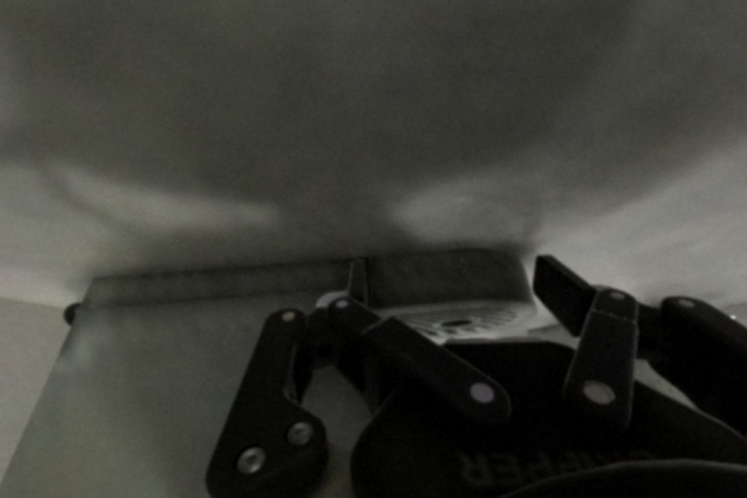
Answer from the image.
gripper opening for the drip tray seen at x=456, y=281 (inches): 1.1
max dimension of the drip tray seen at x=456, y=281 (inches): 3.6
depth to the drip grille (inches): 7.5
